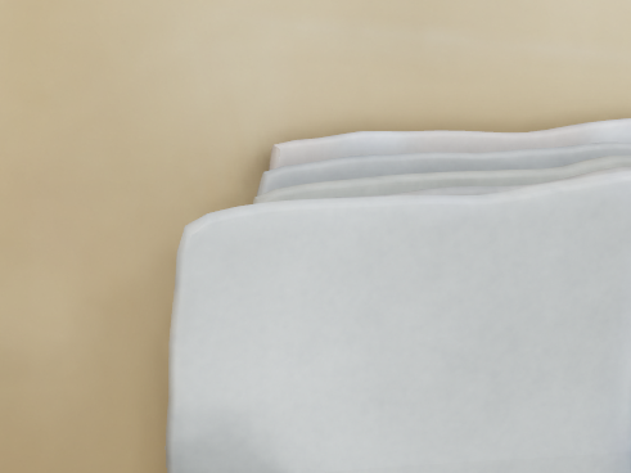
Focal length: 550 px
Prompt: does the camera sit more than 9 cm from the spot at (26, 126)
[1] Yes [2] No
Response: 1

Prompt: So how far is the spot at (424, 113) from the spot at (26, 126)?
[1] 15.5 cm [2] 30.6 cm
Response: 1

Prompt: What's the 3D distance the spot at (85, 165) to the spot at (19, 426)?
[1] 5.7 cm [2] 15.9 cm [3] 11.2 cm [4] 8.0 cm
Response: 3

